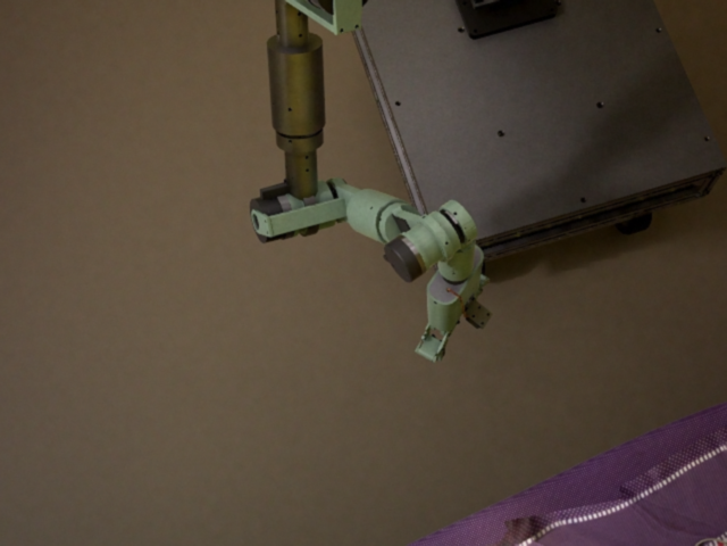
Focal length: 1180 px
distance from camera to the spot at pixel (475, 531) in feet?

roughly 4.9 feet

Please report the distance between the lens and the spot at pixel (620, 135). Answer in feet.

roughly 6.9 feet

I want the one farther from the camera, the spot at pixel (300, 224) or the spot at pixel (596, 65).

the spot at pixel (596, 65)

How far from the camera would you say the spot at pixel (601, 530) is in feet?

roughly 4.9 feet

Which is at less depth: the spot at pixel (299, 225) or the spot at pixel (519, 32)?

the spot at pixel (299, 225)

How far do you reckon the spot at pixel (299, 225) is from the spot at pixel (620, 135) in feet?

roughly 2.4 feet

